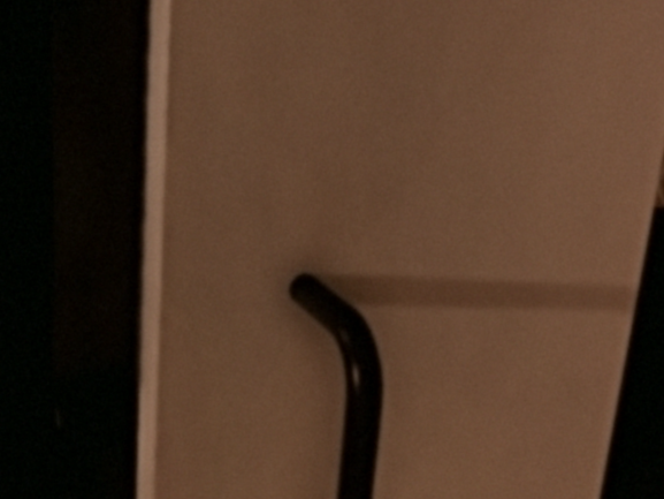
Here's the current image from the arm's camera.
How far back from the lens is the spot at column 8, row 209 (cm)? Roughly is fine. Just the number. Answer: 64
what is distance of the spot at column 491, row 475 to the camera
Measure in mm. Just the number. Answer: 187
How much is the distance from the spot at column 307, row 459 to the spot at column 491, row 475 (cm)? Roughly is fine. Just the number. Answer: 6
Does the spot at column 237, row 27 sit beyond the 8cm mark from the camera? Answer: yep
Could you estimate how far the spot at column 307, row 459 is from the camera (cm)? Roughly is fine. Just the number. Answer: 16
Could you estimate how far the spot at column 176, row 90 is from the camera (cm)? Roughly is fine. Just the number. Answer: 13
